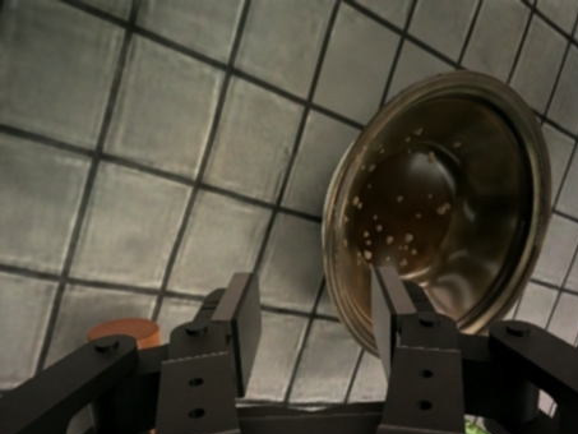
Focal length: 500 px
Do the fingers need to come up or go down in the wrist cam's view to aim at point x=137, y=19?
a: up
b: down
a
Which is closest to the gripper fingers — point x=33, y=321 or point x=457, y=276?
a: point x=33, y=321
b: point x=457, y=276
a
How far in the gripper's pointing direction does point x=137, y=19 lie beyond the fingertips?
a: 3.7 inches
b: 6.6 inches
c: 2.1 inches
d: 1.2 inches
c
Measure the sideways offset of point x=137, y=19 from the jaws.
a: left by 2.5 inches
b: right by 2.5 inches
a
